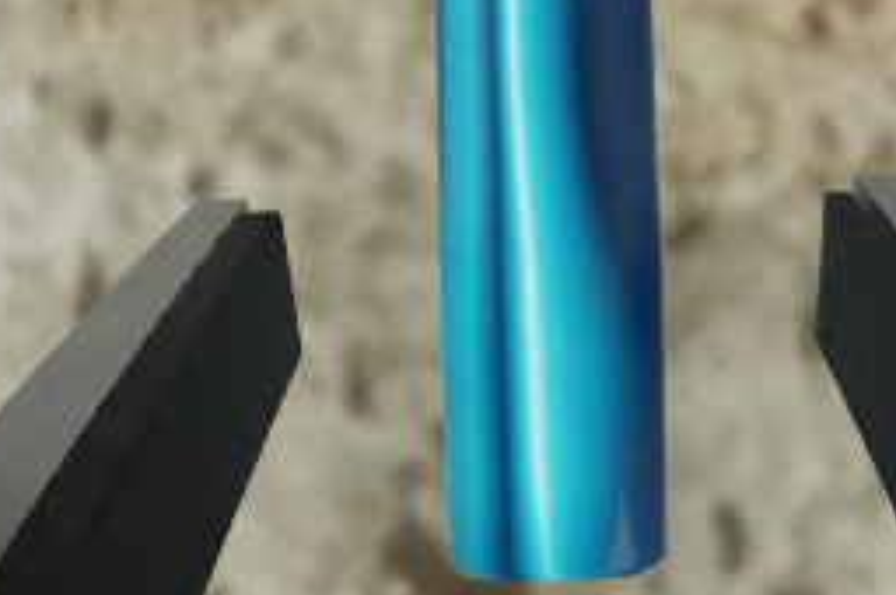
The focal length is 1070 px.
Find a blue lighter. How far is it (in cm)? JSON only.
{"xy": [586, 257], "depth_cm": 8.0}
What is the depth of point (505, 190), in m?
0.08
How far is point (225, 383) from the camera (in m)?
0.06
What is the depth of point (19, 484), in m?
0.04
